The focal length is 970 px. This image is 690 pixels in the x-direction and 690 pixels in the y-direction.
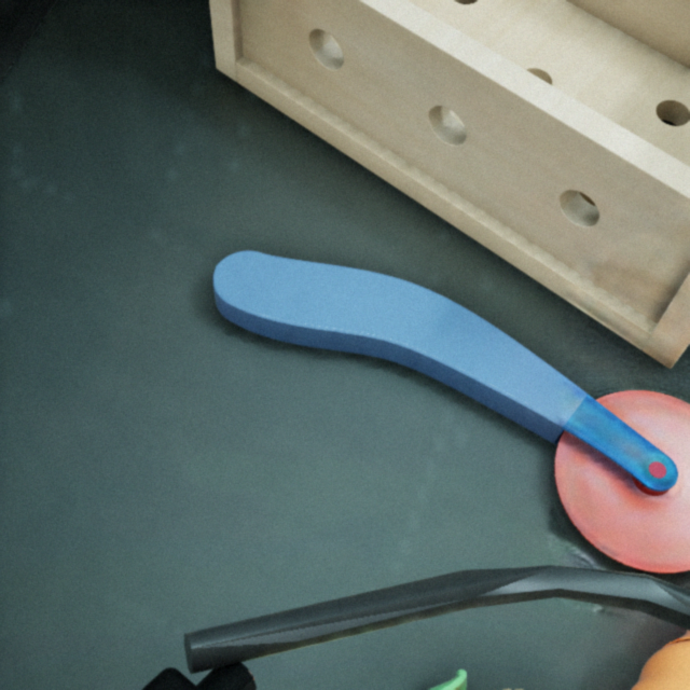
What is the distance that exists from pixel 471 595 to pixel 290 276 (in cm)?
20.1

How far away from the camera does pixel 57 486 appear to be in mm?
296

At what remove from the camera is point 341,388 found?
0.32 meters

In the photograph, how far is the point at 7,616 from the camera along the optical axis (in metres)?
0.28

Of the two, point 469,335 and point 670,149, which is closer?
point 469,335

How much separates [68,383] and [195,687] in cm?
21.3

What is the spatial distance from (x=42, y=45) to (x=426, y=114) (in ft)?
0.54

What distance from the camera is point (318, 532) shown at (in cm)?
29.2

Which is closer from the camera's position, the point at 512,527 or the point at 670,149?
the point at 512,527

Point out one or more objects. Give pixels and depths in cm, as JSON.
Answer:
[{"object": "toy pizza cutter", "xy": [649, 495], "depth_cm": 29.3}]

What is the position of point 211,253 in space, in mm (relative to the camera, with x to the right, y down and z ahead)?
(-47, -32, 340)

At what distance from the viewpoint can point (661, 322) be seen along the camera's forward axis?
0.31 m

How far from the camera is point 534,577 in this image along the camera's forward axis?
13.4 cm

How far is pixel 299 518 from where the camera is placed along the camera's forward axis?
0.29m

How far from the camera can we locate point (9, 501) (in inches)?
11.54

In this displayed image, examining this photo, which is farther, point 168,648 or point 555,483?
point 555,483

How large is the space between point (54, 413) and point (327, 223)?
0.12 metres

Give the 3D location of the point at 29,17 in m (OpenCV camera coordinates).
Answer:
(-0.128, -0.133, 0.395)
